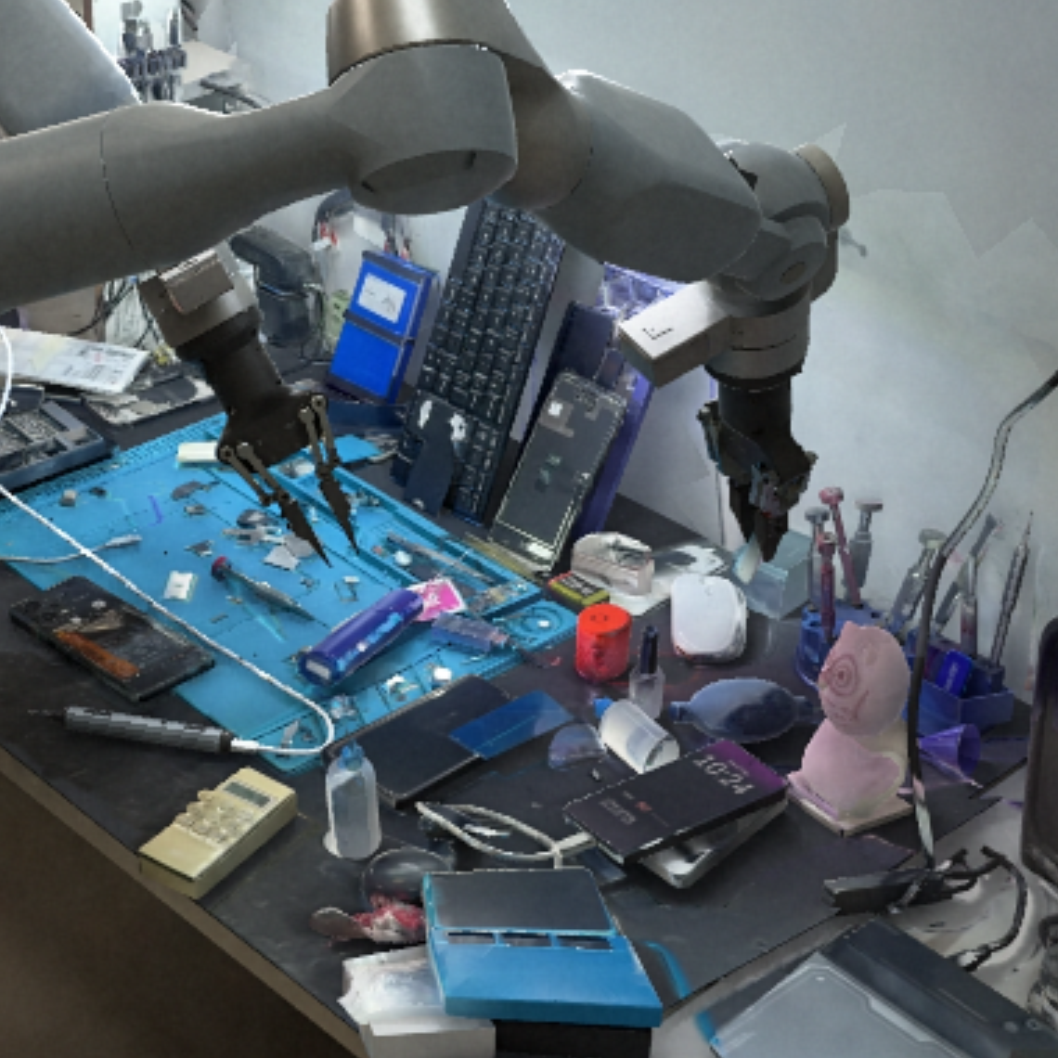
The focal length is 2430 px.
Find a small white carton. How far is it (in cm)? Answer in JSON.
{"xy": [402, 1048], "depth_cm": 147.8}
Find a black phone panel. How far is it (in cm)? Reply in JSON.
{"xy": [530, 522], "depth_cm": 199.1}
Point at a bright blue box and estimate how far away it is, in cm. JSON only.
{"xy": [583, 1003], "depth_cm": 147.0}
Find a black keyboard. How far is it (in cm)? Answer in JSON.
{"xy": [519, 274], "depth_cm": 200.9}
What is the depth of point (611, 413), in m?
1.968
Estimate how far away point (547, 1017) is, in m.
1.477
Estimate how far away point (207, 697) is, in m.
1.822
